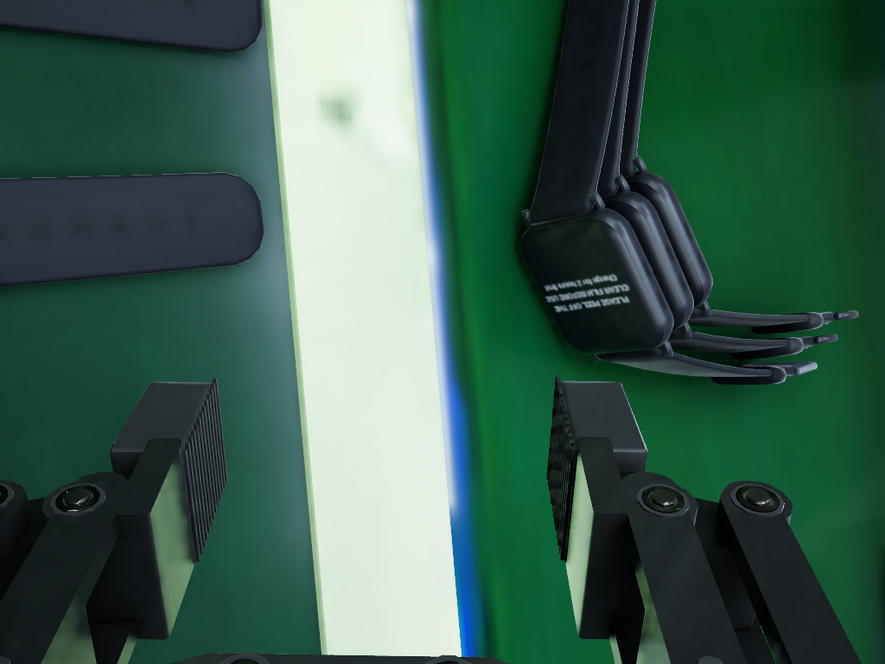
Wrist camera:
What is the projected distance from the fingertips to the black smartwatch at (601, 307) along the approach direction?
120 millimeters.
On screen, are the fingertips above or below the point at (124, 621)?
Above.
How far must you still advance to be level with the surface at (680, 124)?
198 millimeters.
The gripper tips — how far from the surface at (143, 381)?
95 millimeters.
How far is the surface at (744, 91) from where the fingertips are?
251 millimeters.
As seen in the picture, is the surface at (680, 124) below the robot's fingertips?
No.
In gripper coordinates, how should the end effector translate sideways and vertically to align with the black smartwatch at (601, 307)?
51 millimeters right and 41 millimeters down.
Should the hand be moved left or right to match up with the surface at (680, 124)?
Right.
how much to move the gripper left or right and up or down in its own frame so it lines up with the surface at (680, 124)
87 millimeters right and 11 millimeters down.
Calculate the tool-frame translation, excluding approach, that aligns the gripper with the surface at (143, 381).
58 millimeters left and 33 millimeters down.
